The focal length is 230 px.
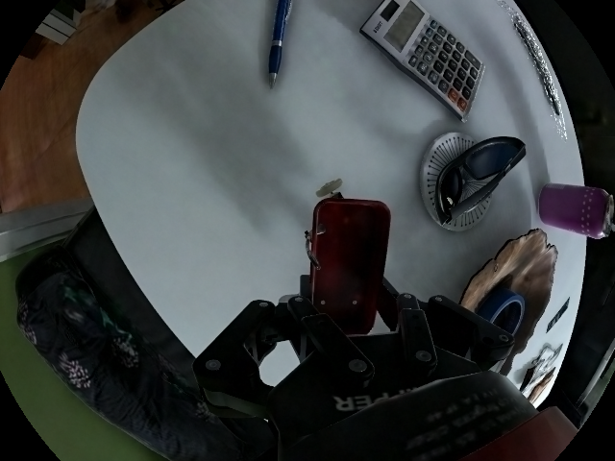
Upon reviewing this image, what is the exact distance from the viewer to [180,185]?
191 mm

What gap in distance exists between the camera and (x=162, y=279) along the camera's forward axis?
20.7cm

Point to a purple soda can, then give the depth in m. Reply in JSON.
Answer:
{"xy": [554, 205], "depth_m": 0.186}

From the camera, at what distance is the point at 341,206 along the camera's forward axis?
155 millimetres

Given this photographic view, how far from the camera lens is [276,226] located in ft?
0.672

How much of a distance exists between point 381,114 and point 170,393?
0.692m

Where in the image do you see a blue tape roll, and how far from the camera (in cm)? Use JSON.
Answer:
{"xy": [515, 317], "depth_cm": 21.6}

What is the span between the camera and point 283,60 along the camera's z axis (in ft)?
0.572

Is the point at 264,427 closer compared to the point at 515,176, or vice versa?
the point at 515,176

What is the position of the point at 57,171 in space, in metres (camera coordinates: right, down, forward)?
(-1.513, -0.357, 0.782)

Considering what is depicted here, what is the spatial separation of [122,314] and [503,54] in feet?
3.015

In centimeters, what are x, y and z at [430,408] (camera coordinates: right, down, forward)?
(2.2, 3.3, 3.0)

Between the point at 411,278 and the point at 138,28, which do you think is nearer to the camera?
the point at 411,278

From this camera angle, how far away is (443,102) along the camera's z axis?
182mm

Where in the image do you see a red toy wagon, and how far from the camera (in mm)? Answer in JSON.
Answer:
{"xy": [356, 279], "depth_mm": 167}

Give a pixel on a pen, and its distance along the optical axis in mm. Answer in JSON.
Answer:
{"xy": [277, 35], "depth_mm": 159}

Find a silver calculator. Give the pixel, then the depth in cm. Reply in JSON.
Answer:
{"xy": [453, 87], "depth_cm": 17.4}

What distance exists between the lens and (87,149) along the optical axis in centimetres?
17.1

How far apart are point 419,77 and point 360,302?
21.1 centimetres

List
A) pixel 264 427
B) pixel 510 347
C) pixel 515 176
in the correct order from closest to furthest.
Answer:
pixel 510 347, pixel 515 176, pixel 264 427

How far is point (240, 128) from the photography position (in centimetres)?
18.5

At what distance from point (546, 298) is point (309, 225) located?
382 mm

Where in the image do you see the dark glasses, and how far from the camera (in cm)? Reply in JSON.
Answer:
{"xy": [482, 155], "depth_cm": 18.7}
